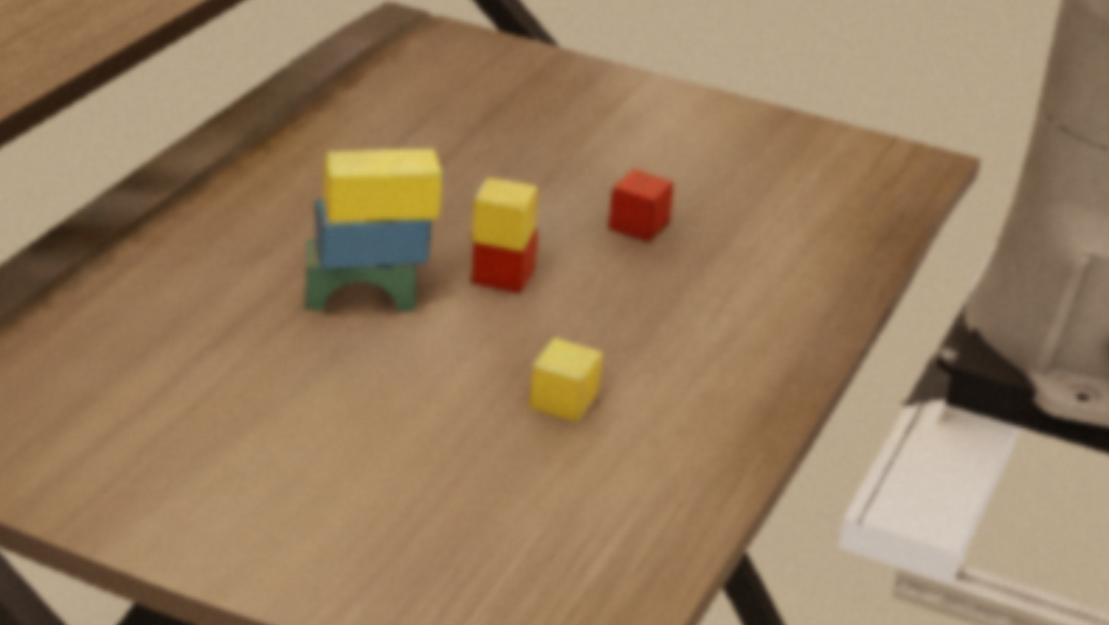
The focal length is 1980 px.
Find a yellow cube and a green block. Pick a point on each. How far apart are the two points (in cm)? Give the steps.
Yellow cube: pixel (578, 367), depth ≈ 103.1 cm
Green block: pixel (406, 280), depth ≈ 110.3 cm
Offset across the image ≈ 10.7 cm
Depth offset = 110.3 - 103.1 = 7.2 cm
Total distance = √(offset across the image² + depth offset²) = √(10.7² + 7.2²) = 12.9 cm
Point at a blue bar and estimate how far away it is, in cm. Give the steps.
Position in the image: (398, 243)
Edge pixels: (315, 235), (429, 235)
Span in the image = 429 - 315 = 114 px
True span ≈ 6.3 cm
Distance = focal length × true span / span in the image = 1980 × 6.3 / 114 = 109.4 cm
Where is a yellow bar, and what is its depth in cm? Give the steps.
Position in the image: (350, 195)
Edge pixels: (323, 185), (441, 185)
Span in the image = 441 - 323 = 118 px
True span ≈ 6.3 cm
Distance = focal length × true span / span in the image = 1980 × 6.3 / 118 = 105.7 cm
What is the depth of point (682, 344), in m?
1.11
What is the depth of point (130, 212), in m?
1.18
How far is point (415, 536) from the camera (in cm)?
94.2
